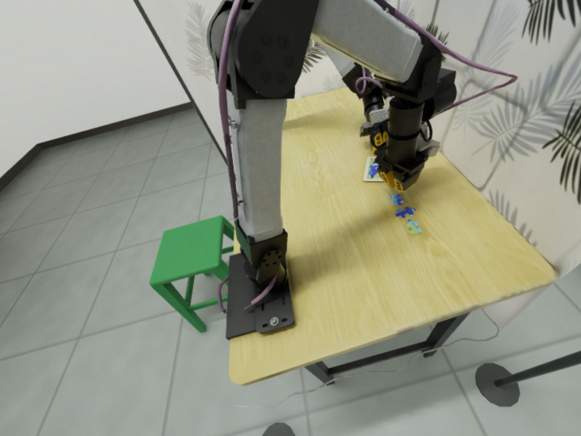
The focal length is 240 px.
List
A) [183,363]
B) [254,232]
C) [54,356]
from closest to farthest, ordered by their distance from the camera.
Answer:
[254,232]
[183,363]
[54,356]

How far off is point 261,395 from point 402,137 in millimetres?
1115

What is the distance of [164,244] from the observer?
110.8cm

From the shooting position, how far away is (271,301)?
0.45 metres

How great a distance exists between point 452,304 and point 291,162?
569mm

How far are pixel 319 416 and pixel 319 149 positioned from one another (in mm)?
998

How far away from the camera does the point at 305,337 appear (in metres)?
0.41

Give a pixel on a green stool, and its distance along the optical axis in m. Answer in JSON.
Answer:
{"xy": [202, 254], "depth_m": 1.010}

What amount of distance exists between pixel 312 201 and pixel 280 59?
1.359ft

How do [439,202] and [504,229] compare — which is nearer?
[504,229]

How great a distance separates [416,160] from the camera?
438mm

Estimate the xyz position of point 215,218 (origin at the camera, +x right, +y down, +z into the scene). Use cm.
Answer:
(-31.4, 0.6, 113.4)

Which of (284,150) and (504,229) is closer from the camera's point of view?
(504,229)

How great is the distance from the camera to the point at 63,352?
1.44 metres

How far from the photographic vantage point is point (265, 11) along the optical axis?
0.20 meters

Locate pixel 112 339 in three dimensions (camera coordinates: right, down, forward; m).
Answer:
(-0.925, 0.656, 1.407)

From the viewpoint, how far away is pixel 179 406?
1.08 metres

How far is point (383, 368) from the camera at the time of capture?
926mm
